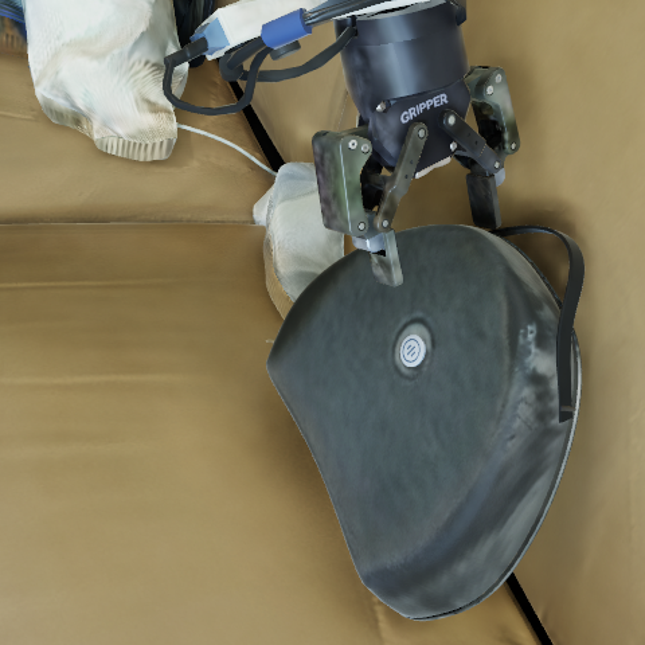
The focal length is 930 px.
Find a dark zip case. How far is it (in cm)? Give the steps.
Pixel: (413, 372)
Endpoints: (425, 225), (425, 620)
Size in pixels = 620 - 225 = 395 px
Real size: about 26.3 cm
Distance = focal length * real size / size in pixels = 930 * 26.3 / 395 = 61.9 cm
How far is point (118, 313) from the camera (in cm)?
76.4
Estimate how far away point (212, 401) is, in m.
0.736
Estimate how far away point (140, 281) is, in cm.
81.1
